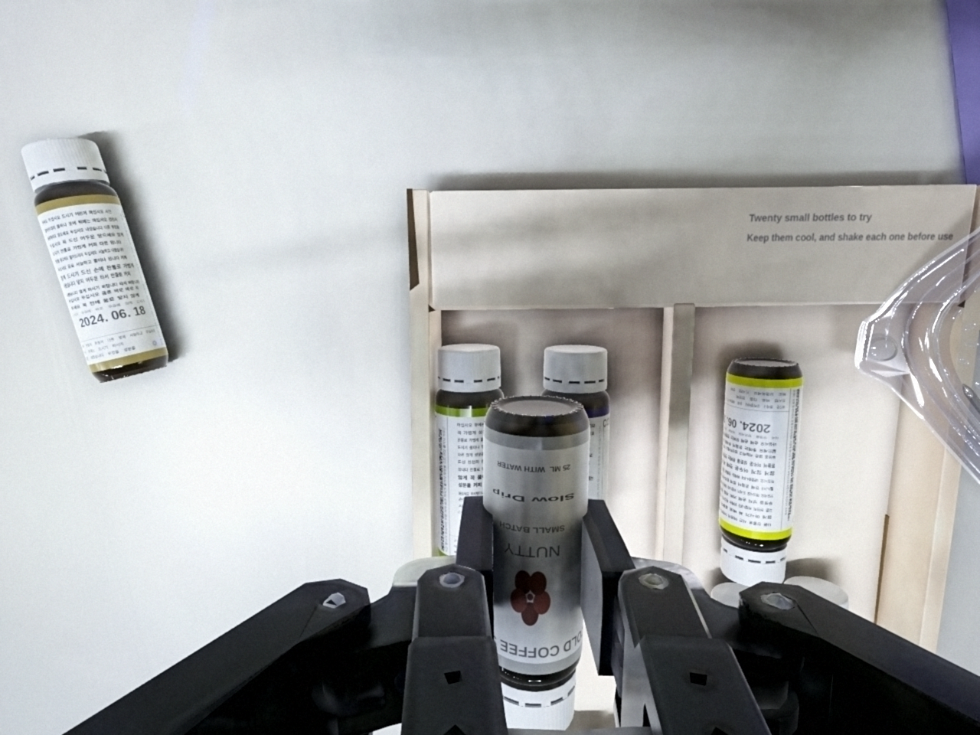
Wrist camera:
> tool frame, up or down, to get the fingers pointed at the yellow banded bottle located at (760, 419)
Up.
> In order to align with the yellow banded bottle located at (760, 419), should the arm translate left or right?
Right.
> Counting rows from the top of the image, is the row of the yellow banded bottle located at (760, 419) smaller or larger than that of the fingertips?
Smaller.
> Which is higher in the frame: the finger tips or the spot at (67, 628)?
The finger tips.
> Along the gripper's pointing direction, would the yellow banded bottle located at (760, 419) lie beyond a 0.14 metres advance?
Nope.
